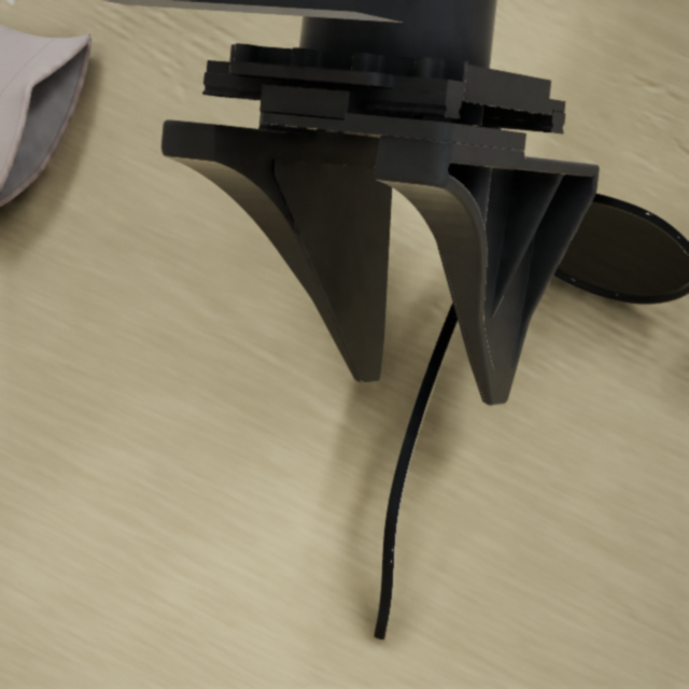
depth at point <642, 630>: 622 mm
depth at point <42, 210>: 687 mm
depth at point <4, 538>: 638 mm
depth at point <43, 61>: 689 mm
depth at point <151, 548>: 635 mm
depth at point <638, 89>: 704 mm
